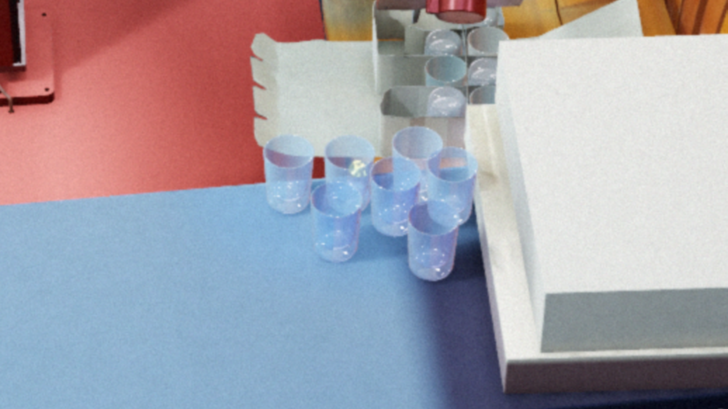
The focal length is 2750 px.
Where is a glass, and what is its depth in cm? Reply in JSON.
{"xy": [336, 208], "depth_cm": 263.6}
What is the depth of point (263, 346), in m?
2.543
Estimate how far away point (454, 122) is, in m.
3.131
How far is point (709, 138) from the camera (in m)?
2.572
